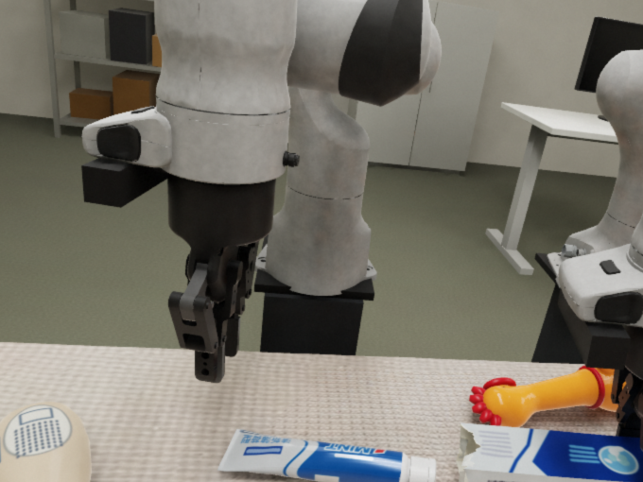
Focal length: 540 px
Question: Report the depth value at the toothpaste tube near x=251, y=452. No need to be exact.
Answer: It's 49 centimeters away.

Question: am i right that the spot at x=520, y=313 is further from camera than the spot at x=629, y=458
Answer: Yes.

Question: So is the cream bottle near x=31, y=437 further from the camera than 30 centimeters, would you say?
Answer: Yes.

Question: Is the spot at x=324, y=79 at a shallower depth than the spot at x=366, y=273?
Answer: Yes.

